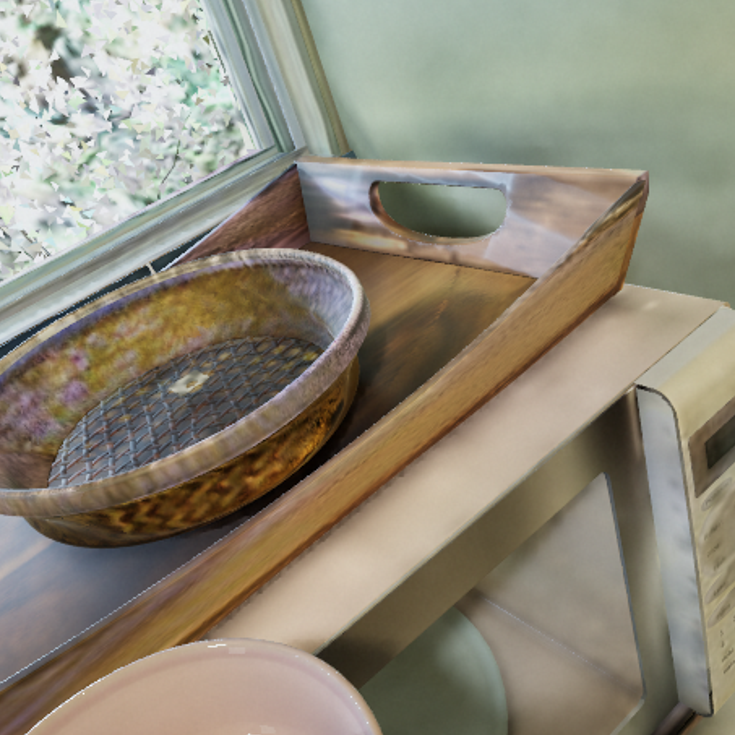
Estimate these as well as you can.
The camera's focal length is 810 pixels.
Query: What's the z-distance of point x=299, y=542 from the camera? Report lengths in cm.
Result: 37.4 cm.
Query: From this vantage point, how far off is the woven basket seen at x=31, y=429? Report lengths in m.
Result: 0.526 m.
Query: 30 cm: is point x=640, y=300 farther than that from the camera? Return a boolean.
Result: True
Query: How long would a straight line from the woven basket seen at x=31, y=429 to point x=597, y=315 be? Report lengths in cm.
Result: 36.0 cm.
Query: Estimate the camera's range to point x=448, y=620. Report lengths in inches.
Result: 24.7 in.
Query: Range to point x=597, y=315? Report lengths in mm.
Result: 493 mm.
